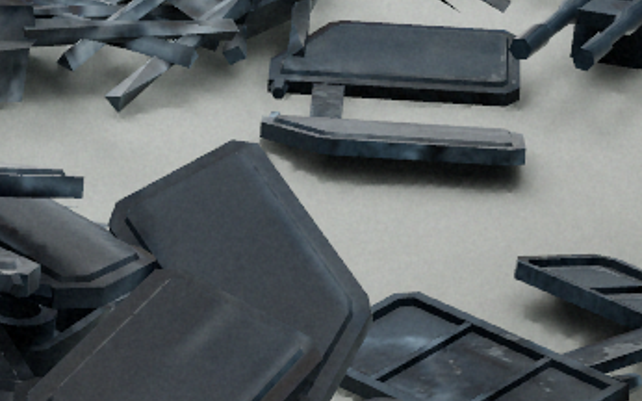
At what distance from the camera does the loose dark grey panel at x=338, y=64 appear?
[A] 0.64 metres
[B] 1.28 metres
A
Say how much deeper the surface at x=410, y=149 sits than the surface at x=266, y=240.
[A] 0.12 metres
[B] 0.27 metres
A
Tell me the distance between the camera and the surface at x=308, y=127.
[A] 1.03 metres
[B] 0.60 metres
B
